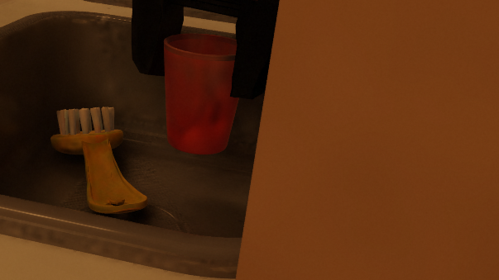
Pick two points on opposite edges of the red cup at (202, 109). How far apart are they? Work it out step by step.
Physical size: about 6.3 cm
Edge pixels: (199, 33), (204, 154)
Apparent size = sqrt((204 - 199)^2 + (154 - 33)^2) = 121 px
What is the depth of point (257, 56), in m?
0.298
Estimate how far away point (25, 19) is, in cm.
36.6
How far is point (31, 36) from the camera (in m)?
0.361
